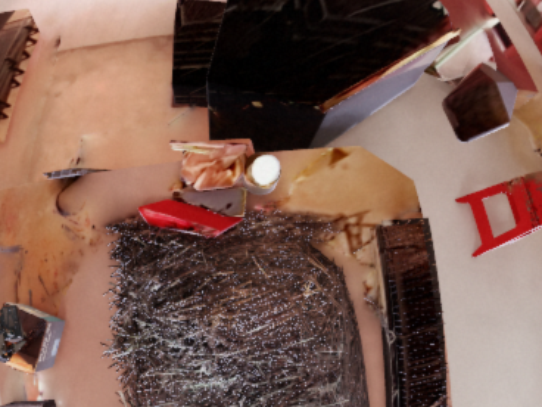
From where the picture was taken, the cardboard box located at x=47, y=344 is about 25.7 in away.
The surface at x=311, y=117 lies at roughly 47.0 in from the camera.
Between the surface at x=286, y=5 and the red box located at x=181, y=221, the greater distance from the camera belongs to the surface at x=286, y=5.
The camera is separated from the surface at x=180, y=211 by 32.8 in.
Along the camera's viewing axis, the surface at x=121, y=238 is 32.4 in out.
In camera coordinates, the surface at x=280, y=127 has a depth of 51.2 in.
